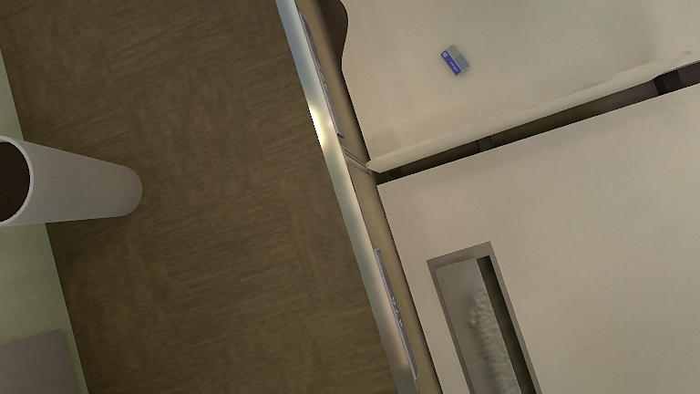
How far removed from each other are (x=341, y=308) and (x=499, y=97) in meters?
1.055

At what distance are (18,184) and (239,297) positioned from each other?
80.1 centimetres

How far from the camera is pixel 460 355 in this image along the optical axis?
3.482ft

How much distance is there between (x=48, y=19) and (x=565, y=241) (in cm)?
213.7

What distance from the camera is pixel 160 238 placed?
2.019 metres

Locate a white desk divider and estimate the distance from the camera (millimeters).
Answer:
(569, 100), 927 millimeters

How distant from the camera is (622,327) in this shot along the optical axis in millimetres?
1008

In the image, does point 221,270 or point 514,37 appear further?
point 221,270

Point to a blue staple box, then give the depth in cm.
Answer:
(454, 57), 107.4 cm

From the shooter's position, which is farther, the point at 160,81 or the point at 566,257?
the point at 160,81

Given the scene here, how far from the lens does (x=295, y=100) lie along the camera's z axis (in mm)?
1937

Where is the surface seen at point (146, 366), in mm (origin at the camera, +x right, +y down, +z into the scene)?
(-769, 638, 2011)

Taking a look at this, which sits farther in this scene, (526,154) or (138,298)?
(138,298)

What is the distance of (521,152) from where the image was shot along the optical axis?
1.055 metres

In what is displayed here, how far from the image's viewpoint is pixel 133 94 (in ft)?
6.775

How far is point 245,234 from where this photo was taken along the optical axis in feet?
6.411

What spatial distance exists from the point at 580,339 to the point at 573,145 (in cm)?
37.4

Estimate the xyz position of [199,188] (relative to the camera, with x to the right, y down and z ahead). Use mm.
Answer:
(-565, -32, 1997)

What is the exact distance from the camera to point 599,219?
3.356ft
